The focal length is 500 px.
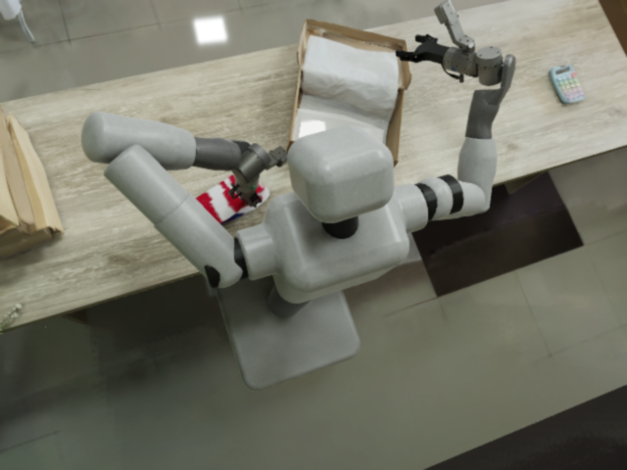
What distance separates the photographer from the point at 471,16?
67.24 inches

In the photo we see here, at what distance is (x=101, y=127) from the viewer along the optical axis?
0.826 m

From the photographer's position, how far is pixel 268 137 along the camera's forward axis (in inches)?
57.95

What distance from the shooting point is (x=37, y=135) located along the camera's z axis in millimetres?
1366

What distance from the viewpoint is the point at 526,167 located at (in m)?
1.584

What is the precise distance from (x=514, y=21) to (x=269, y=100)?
3.025 ft

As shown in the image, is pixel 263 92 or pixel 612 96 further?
pixel 612 96

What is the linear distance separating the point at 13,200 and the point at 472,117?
1083 mm

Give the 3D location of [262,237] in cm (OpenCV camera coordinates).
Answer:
(-9.6, 0.5, 93.0)

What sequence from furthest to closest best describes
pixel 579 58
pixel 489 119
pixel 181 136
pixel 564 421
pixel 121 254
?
pixel 564 421 → pixel 579 58 → pixel 121 254 → pixel 489 119 → pixel 181 136

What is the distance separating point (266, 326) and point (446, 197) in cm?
109.8

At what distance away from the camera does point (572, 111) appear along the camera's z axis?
1.670 metres

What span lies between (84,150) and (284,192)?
2.157 ft

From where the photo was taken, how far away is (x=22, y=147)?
49.18 inches

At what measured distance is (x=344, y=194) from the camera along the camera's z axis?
2.501 feet

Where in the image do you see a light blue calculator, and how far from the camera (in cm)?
(568, 86), 166.7 cm

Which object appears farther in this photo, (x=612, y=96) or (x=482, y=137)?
(x=612, y=96)

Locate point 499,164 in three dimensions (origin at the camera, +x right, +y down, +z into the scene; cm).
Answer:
(58.3, -22.3, 157.2)

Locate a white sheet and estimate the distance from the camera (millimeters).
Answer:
(367, 86), 1441 millimeters
